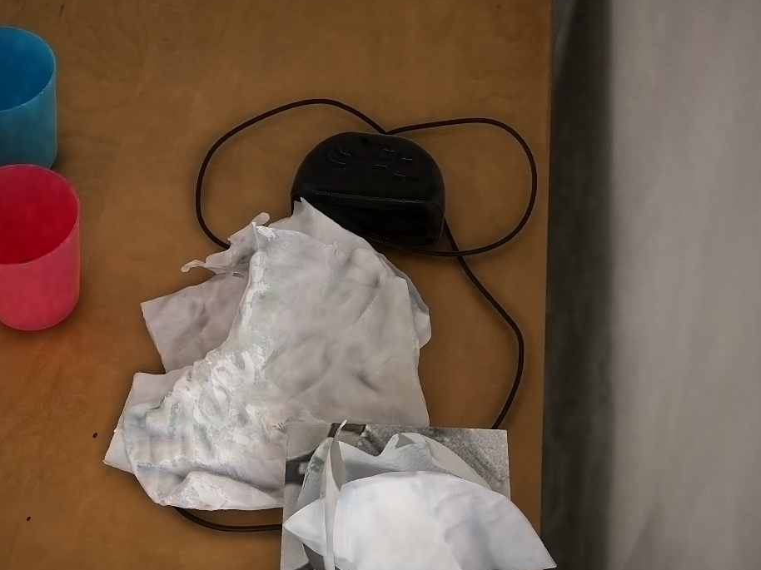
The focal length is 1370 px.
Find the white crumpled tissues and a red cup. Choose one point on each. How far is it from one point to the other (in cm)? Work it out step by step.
White crumpled tissues: at (296, 336), depth ≈ 78.7 cm
Red cup: at (22, 270), depth ≈ 78.2 cm
Difference in the image plane ≈ 16.2 cm
Depth difference = 78.7 - 78.2 = 0.5 cm
Straight-line distance = √(difference in the image plane² + depth difference²) = √(16.2² + 0.5²) = 16.2 cm
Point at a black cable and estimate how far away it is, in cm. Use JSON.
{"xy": [352, 111], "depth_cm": 94.2}
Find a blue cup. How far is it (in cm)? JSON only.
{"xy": [12, 84], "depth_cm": 92.2}
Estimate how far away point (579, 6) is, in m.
1.264
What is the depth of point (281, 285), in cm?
78.3
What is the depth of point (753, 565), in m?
0.488
